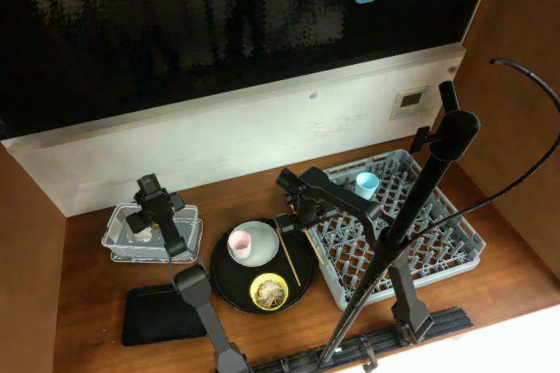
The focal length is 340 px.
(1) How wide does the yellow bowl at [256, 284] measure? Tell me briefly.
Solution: Close to 11.7 cm.
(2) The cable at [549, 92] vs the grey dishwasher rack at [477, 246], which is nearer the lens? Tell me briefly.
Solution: The cable is nearer.
